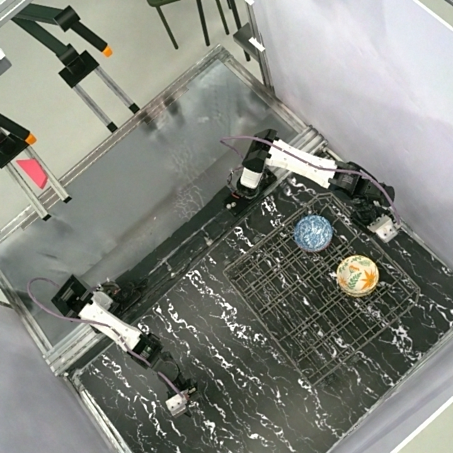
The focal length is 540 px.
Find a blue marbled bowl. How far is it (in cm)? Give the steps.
Pixel: (313, 234)
Endpoints: (294, 233), (331, 233)
Apparent size = 331 - 294 = 37 px
Physical size ≈ 11.8 cm
Distance = focal length × physical size / apparent size = 540 × 11.8 / 37 = 172.2 cm
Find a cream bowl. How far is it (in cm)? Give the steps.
Pixel: (359, 272)
Endpoints: (336, 274), (378, 274)
Apparent size = 378 - 336 = 42 px
Physical size ≈ 12.3 cm
Distance = focal length × physical size / apparent size = 540 × 12.3 / 42 = 158.1 cm
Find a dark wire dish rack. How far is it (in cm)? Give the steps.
Pixel: (260, 241)
Endpoints: (278, 225), (368, 341)
Apparent size = √((368 - 278)² + (341 - 225)²) = 147 px
Physical size ≈ 45.5 cm
Distance = focal length × physical size / apparent size = 540 × 45.5 / 147 = 167.1 cm
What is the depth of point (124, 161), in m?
2.02
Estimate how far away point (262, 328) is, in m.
1.73
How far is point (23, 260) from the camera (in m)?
1.98
